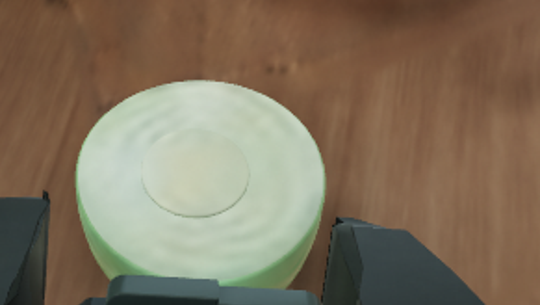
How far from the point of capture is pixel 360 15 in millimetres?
249

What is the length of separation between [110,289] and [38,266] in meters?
0.057

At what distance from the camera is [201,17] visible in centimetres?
25.8

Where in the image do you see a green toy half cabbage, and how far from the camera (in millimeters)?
(147, 201), 183 millimeters

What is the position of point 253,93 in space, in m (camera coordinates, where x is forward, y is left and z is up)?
(0.203, 0.004, 0.013)

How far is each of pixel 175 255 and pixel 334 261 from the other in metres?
0.035

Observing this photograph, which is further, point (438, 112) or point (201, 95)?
point (438, 112)

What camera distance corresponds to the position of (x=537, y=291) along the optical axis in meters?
0.200

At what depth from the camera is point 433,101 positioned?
23.0cm

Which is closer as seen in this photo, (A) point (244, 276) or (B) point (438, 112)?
(A) point (244, 276)

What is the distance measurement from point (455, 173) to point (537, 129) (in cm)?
2.2

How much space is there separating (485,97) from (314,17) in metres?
0.051

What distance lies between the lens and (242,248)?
0.178 m

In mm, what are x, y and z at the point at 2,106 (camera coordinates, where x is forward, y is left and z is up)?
(250, 74, 12)

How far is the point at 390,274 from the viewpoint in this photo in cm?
14.1

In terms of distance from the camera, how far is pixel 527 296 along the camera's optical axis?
0.200 metres

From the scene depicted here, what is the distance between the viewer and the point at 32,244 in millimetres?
142

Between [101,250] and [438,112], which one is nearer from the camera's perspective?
[101,250]
